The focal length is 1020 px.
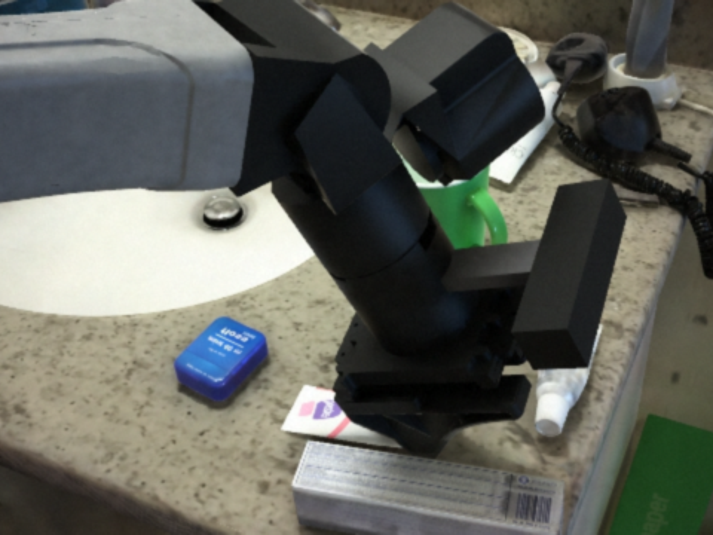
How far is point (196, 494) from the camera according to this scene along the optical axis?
587mm

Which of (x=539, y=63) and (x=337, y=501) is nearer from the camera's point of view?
(x=337, y=501)

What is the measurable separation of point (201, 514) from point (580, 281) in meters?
0.271

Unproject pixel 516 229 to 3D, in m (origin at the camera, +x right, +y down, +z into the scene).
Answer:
(0.115, -0.027, 0.734)

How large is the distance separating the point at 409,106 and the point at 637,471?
2.556 feet

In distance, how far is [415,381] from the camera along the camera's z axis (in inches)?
19.34

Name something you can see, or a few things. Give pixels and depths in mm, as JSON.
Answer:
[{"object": "sink drain stopper", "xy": [223, 214], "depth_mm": 993}, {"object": "green box", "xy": [679, 470], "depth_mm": 1091}, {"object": "blue floss box", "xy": [228, 363], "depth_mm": 635}]

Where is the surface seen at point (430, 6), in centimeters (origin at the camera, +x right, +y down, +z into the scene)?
(6.8, -24.1, 94.3)

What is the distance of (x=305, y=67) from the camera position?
0.369 metres

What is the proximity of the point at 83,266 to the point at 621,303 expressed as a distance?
496mm

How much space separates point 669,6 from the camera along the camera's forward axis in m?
0.780

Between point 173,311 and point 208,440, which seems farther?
point 173,311

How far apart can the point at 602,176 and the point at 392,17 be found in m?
0.301

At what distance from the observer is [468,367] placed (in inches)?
18.53

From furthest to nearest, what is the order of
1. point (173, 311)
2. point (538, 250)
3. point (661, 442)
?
1. point (661, 442)
2. point (173, 311)
3. point (538, 250)

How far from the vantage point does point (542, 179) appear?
77.4cm

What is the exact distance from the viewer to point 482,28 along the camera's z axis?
1.430 feet

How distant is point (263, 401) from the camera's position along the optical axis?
63.4 cm
